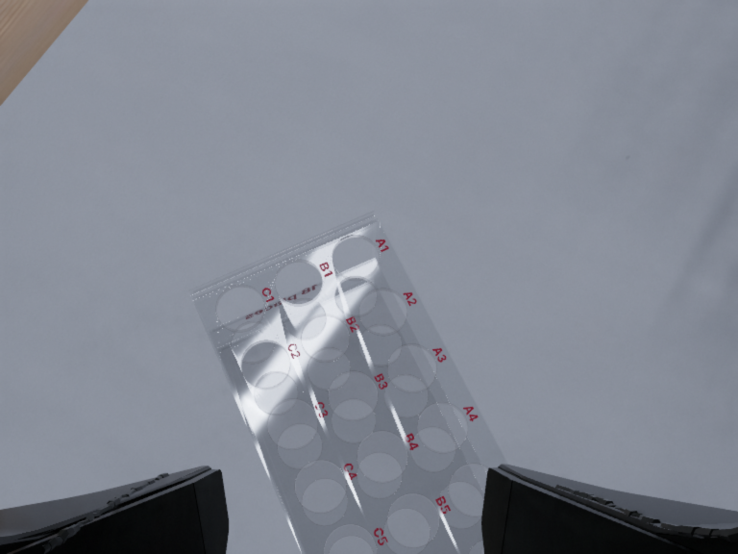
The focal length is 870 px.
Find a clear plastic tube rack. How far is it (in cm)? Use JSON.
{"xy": [390, 416], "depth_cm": 30.9}
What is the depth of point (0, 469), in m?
0.37
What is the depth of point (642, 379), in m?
0.39
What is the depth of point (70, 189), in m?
0.42
